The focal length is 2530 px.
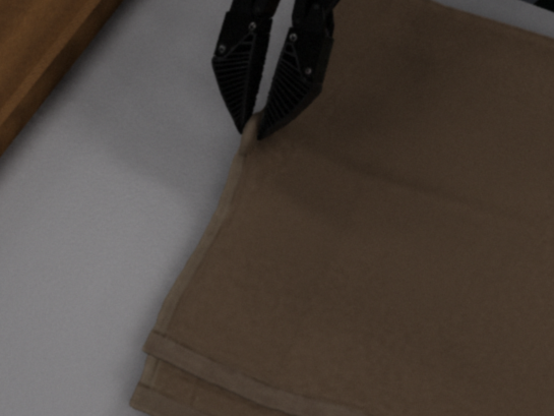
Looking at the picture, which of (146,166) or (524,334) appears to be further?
(146,166)

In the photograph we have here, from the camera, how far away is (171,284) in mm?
1637

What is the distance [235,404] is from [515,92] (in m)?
0.322

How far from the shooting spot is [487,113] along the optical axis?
171.5cm

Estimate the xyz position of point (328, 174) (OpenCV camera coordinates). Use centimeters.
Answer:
(3.4, -2.2, 167.5)

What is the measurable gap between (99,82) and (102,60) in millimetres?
22

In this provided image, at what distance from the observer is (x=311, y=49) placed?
1.634 meters

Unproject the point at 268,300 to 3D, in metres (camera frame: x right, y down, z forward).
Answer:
(-0.005, 0.059, 1.611)

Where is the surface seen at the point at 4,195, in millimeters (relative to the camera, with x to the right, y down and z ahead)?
(-183, -8, 1693)

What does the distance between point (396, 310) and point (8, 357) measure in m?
0.248

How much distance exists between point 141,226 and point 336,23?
0.207 metres

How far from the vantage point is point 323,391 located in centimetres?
157.0

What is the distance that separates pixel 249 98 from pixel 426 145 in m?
0.129

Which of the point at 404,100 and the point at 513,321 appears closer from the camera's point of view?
the point at 513,321

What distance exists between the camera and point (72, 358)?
5.250 ft

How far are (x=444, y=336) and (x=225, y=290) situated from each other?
142 millimetres

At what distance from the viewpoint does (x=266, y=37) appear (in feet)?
5.458

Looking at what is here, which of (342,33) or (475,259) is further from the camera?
(342,33)

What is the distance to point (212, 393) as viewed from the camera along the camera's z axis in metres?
1.565

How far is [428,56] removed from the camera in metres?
1.749

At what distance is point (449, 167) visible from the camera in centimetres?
168.5
